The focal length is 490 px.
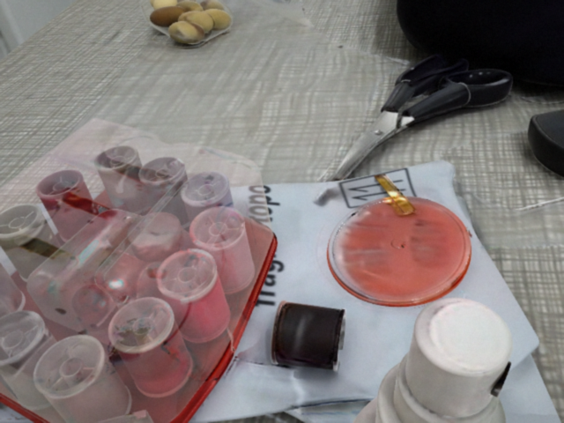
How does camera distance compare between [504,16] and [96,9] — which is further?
[96,9]

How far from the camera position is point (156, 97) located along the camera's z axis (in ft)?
1.291

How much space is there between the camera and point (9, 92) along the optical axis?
429 mm

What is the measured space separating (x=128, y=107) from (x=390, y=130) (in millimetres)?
207

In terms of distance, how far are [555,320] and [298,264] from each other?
0.110m

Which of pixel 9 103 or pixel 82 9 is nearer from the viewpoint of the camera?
pixel 9 103

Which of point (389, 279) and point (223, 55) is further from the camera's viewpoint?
point (223, 55)

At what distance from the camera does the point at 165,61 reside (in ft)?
1.465

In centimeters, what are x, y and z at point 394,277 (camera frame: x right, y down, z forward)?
(4.8, 2.8, 20.8)

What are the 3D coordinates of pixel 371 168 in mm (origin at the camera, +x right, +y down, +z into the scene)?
(54, -26, 293)

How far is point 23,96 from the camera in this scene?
16.57 inches

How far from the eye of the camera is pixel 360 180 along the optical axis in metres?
0.265

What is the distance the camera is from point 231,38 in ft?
1.548

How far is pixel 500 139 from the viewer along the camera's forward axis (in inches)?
11.89

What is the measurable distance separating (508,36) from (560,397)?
239 millimetres

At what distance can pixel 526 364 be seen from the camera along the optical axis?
0.604 feet

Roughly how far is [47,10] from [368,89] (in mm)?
1382
